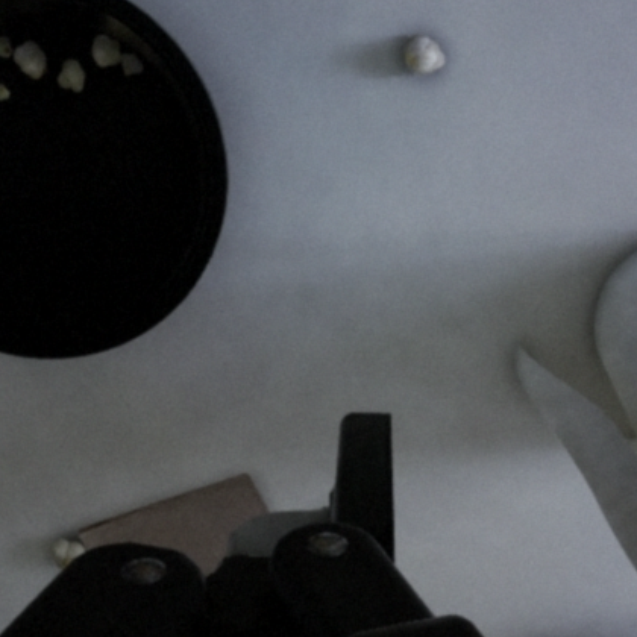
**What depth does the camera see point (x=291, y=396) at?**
60.3 cm

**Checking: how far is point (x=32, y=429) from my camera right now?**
62.4 cm

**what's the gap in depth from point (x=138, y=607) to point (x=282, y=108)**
45.3 cm

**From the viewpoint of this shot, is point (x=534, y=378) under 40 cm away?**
Nope

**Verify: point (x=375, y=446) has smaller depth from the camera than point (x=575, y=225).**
Yep

